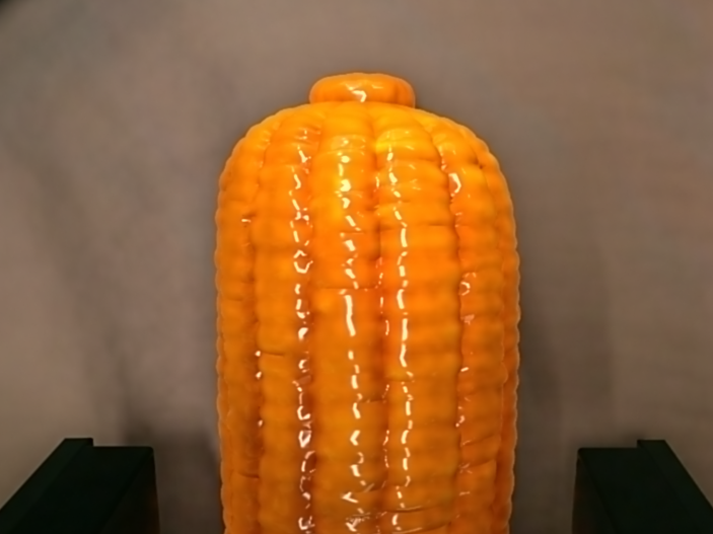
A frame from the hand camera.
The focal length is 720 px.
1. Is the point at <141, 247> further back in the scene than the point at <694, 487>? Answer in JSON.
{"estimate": true}
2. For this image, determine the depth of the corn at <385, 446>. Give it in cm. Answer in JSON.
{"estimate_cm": 9.3}
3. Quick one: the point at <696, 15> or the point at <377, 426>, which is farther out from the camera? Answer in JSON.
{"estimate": "point at <696, 15>"}
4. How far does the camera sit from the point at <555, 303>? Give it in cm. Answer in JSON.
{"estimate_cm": 13.7}
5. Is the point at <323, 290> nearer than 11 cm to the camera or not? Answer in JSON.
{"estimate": true}
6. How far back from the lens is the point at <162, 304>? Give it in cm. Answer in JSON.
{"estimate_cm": 14.0}
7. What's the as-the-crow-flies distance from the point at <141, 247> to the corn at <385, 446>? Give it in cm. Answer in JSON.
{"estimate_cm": 7.0}
